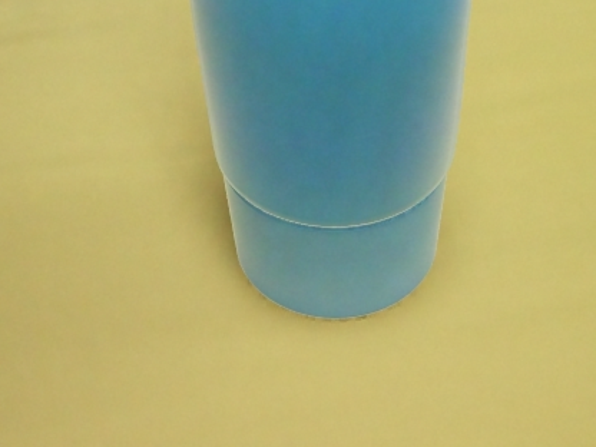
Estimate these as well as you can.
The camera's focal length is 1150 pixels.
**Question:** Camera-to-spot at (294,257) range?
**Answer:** In this image, the depth of the spot at (294,257) is roughly 0.159 m.

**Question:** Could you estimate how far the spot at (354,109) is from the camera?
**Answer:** The spot at (354,109) appears at a camera distance of 0.134 m.

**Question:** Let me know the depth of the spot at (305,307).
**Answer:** The distance between the lens and the spot at (305,307) is 0.167 m.

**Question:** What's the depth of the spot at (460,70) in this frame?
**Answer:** In camera coordinates, the spot at (460,70) has a depth of 0.141 m.

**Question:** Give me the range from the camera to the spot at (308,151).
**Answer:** The spot at (308,151) has a depth from the camera of 0.141 m.

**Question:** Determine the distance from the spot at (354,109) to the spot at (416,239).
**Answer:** Going straight from the spot at (354,109) to the spot at (416,239) covers 0.033 m.

